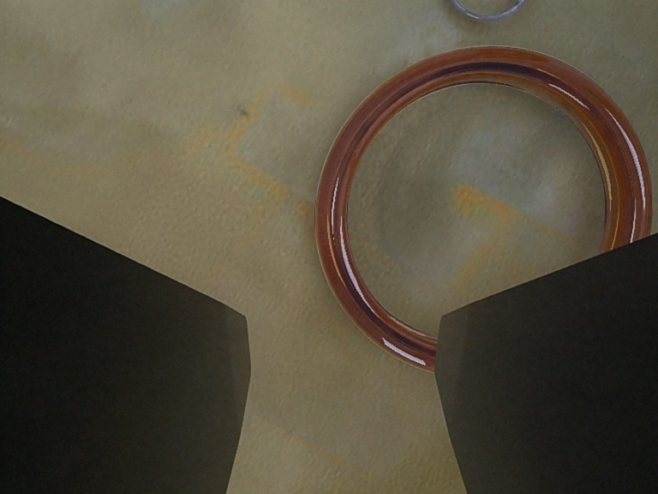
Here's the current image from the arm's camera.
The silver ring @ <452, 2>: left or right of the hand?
right
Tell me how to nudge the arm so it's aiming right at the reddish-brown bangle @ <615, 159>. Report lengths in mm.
right by 60 and up by 14
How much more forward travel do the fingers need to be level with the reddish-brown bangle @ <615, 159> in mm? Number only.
44
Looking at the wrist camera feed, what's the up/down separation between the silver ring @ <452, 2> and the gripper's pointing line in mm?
up by 43
